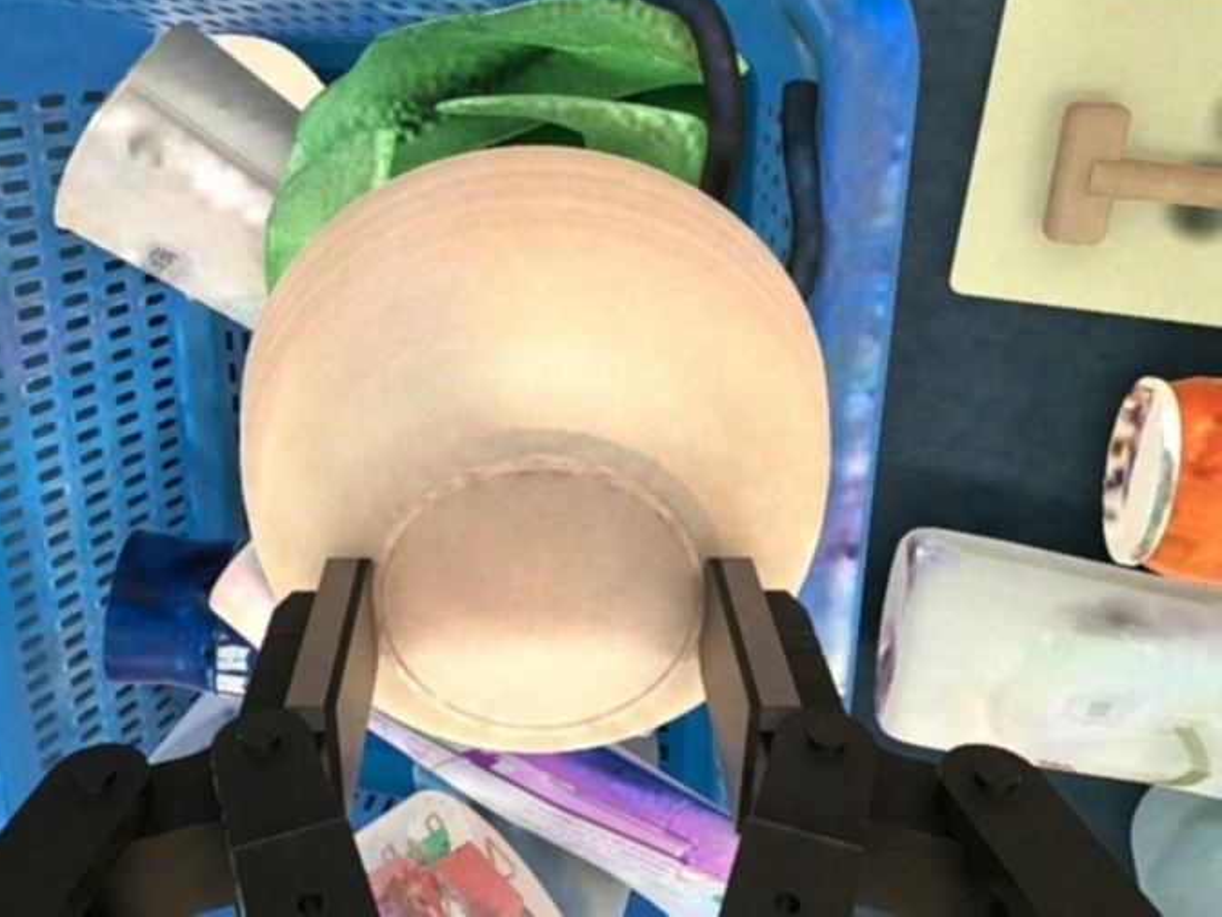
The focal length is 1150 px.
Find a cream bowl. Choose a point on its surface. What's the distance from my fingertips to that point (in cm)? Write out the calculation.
Where the fingertips would meet: at (539, 618), depth: about 18.0 cm
Cream bowl: at (560, 364), depth: about 17.3 cm
Forward = object depth - fingertip depth = 17.3 - 18.0 = -0.7 cm
Right of the fingertips: about 0.3 cm
Down from the fingertips: about -4.0 cm
Straight-line distance = sqrt(forward^2 + right^2 + down^2) = sqrt((-0.7)^2 + 0.3^2 + (-4.0)^2) = 4.1 cm
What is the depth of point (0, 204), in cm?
33.8
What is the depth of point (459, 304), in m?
0.18
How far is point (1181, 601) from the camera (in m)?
0.32
